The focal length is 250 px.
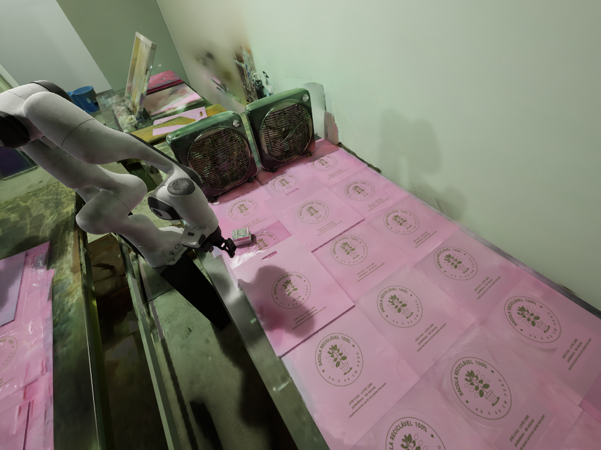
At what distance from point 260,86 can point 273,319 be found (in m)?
1.609

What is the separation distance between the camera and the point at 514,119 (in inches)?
29.76

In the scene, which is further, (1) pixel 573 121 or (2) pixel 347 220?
(2) pixel 347 220

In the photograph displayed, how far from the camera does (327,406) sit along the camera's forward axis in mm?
725

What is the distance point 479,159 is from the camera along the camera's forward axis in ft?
2.947

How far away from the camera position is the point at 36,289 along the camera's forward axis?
3.588 ft

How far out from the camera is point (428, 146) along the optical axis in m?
1.041

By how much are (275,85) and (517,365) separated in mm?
1982

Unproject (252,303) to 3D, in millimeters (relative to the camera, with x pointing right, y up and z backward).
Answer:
(-183, -302, -948)

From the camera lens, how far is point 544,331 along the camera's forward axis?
0.801 m

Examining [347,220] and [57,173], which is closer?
[57,173]

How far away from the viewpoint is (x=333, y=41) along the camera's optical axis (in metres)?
1.175

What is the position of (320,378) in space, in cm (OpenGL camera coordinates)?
(6.1, -47.8, -77.3)

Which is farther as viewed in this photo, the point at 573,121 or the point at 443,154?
the point at 443,154

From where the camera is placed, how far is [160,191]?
69.8 cm

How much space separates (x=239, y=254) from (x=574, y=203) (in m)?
1.169

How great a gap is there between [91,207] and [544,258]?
1563 millimetres
